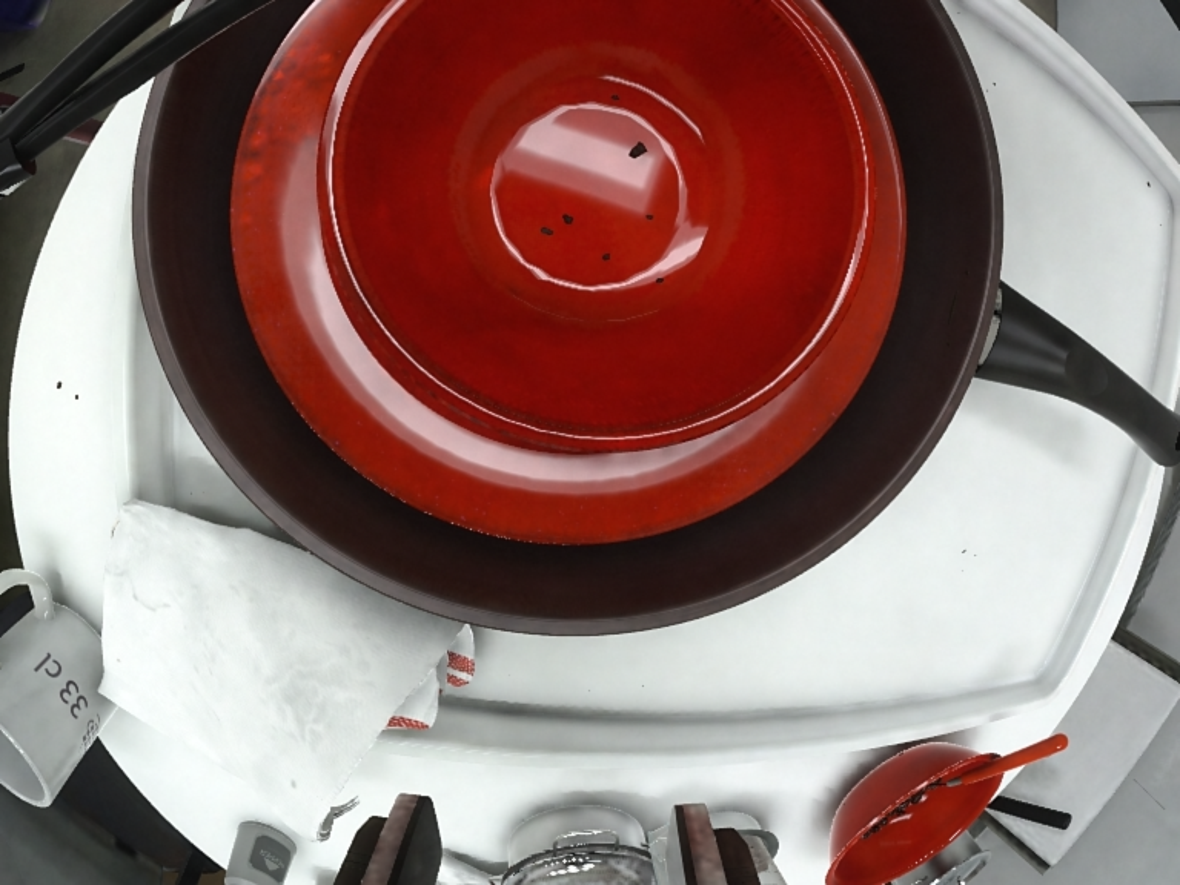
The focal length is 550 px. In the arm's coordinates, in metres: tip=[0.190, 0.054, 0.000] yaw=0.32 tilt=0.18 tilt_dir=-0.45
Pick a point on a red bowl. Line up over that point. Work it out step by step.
Red bowl: pixel (573, 245)
Where the gripper would land: (532, 623)
Gap right in the image ≈ 0.021 m
Gap up in the image ≈ 0.123 m
Image right, in the arm's axes = (cos(yaw), sin(yaw)) = (cos(0.32), sin(0.32)) = (0.949, 0.315)
Image up, in the arm's axes = (-sin(yaw), cos(yaw)) = (-0.315, 0.949)
Move = gap right × image right + gap up × image up = 0.021 × (0.949, 0.315) + 0.123 × (-0.315, 0.949) = (-0.019, 0.123) m
Goal = tip + move = (0.190, 0.054) + (-0.019, 0.123) = (0.171, 0.177) m
Length of the move = √((-0.019)² + 0.123²) = 0.124 m
Lined up already (within 0.02 m)? 0.124 ≥ 0.02, so no
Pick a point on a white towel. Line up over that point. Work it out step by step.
White towel: pixel (274, 710)
Where the gripper would land: (532, 623)
Gap right in the image ≈ -0.103 m
Gap up in the image ≈ -0.037 m
Image right, in the arm's axes = (cos(yaw), sin(yaw)) = (cos(0.32), sin(0.32)) = (0.949, 0.315)
Image up, in the arm's axes = (-sin(yaw), cos(yaw)) = (-0.315, 0.949)
Move = gap right × image right + gap up × image up = -0.103 × (0.949, 0.315) + (-0.037) × (-0.315, 0.949) = (-0.086, -0.068) m
Goal = tip + move = (0.190, 0.054) + (-0.086, -0.068) = (0.104, -0.014) m
Length of the move = √((-0.086)² + (-0.068)²) = 0.110 m
Lined up already (within 0.02 m)? 0.110 ≥ 0.02, so no
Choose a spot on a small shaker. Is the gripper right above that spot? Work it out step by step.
Small shaker: pixel (255, 856)
Where the gripper would land: (532, 623)
Gap right in the image ≈ -0.202 m
Gap up in the image ≈ -0.224 m
Image right, in the arm's axes = (cos(yaw), sin(yaw)) = (cos(0.32), sin(0.32)) = (0.949, 0.315)
Image up, in the arm's axes = (-sin(yaw), cos(yaw)) = (-0.315, 0.949)
Move = gap right × image right + gap up × image up = -0.202 × (0.949, 0.315) + (-0.224) × (-0.315, 0.949) = (-0.121, -0.276) m
Goal = tip + move = (0.190, 0.054) + (-0.121, -0.276) = (0.069, -0.222) m
Length of the move = √((-0.121)² + (-0.276)²) = 0.301 m
Lined up (within 0.02 m)? 0.301 ≥ 0.02, so no
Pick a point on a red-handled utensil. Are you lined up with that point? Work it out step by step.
Red-handled utensil: pixel (1005, 762)
Where the gripper would land: (532, 623)
Gap right in the image ≈ 0.305 m
Gap up in the image ≈ -0.175 m
Image right, in the arm's axes = (cos(yaw), sin(yaw)) = (cos(0.32), sin(0.32)) = (0.949, 0.315)
Image up, in the arm's axes = (-sin(yaw), cos(yaw)) = (-0.315, 0.949)
Move = gap right × image right + gap up × image up = 0.305 × (0.949, 0.315) + (-0.175) × (-0.315, 0.949) = (0.345, -0.070) m
Goal = tip + move = (0.190, 0.054) + (0.345, -0.070) = (0.535, -0.016) m
Length of the move = √(0.345² + (-0.070)²) = 0.352 m
Lined up (within 0.02 m)? 0.352 ≥ 0.02, so no
